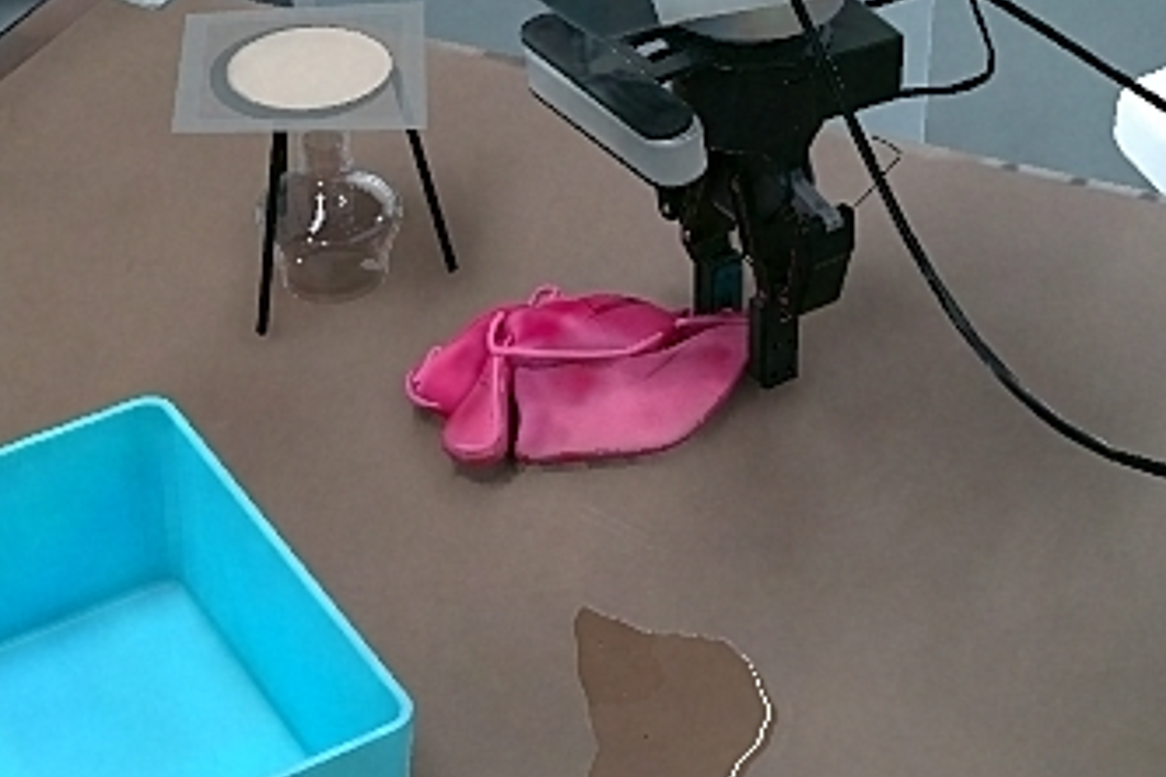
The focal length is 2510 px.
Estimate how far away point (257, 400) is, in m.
1.255
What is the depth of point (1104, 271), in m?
1.318
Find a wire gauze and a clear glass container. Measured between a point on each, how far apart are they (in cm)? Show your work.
Wire gauze: at (274, 75), depth ≈ 126.9 cm
Clear glass container: at (320, 229), depth ≈ 128.3 cm
Offset across the image ≈ 8.0 cm
Depth offset = 128.3 - 126.9 = 1.4 cm
Distance = √(offset across the image² + depth offset²) = √(8.0² + 1.4²) = 8.1 cm
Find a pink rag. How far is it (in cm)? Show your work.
Position in the image: (568, 344)
Edge pixels: (406, 376), (738, 376)
Apparent span = 738 - 406 = 332 px
Real span ≈ 16.4 cm
Depth = focal length · real span / apparent span = 2510 · 16.4 / 332 = 124.0 cm
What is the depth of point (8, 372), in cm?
128.3
